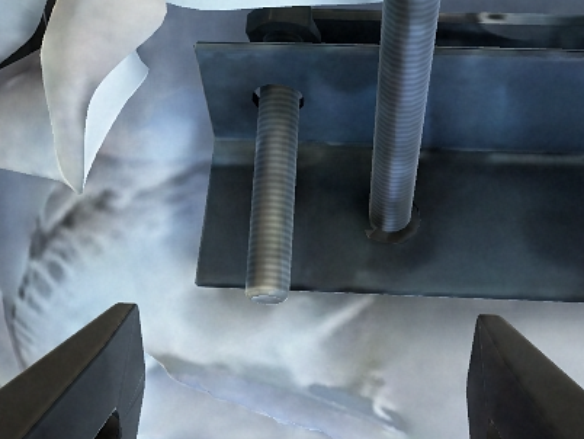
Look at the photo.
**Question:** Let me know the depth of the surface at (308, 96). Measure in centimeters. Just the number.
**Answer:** 15.8

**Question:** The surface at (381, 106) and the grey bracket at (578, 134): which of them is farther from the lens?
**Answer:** grey bracket at (578, 134)

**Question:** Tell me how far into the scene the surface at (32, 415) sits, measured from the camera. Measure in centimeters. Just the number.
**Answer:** 8.0

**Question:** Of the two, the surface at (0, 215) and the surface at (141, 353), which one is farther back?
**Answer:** surface at (0, 215)

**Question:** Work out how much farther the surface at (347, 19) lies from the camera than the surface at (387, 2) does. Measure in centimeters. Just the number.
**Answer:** 4.1

